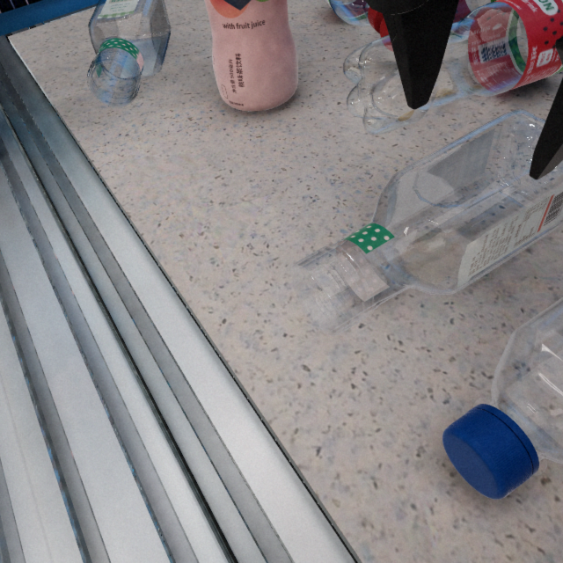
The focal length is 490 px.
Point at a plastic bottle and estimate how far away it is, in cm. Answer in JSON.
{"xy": [244, 45], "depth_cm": 36.0}
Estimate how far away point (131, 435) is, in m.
0.241
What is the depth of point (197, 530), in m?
0.201
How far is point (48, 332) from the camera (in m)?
0.277
